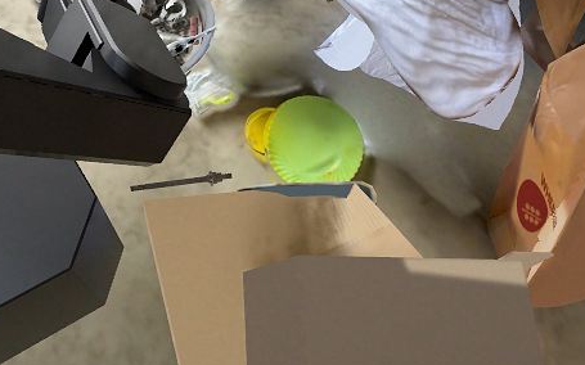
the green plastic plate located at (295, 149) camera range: 104.6 cm.
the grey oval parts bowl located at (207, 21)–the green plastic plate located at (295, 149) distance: 25.0 cm.
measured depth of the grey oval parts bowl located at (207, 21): 102.8 cm.
